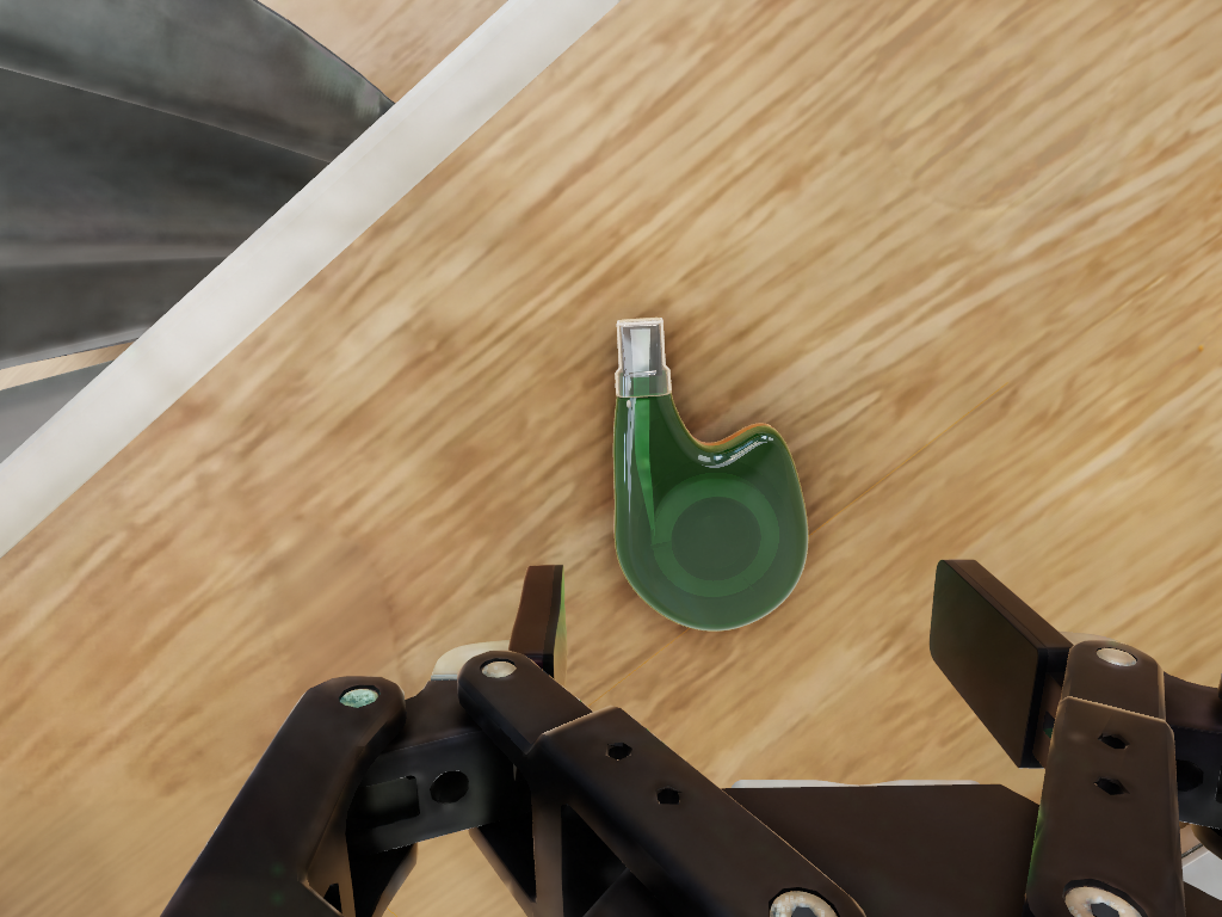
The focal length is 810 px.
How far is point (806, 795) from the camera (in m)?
0.09
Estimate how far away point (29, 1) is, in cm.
28.1
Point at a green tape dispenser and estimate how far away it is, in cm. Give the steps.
Pixel: (703, 534)
Edges: (613, 474), (798, 474)
Size in the image = 798 - 613 = 185 px
True size ≈ 4.7 cm
Distance from the camera = focal length · true size / size in the image = 810 · 4.7 / 185 = 20.6 cm
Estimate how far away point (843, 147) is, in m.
0.20
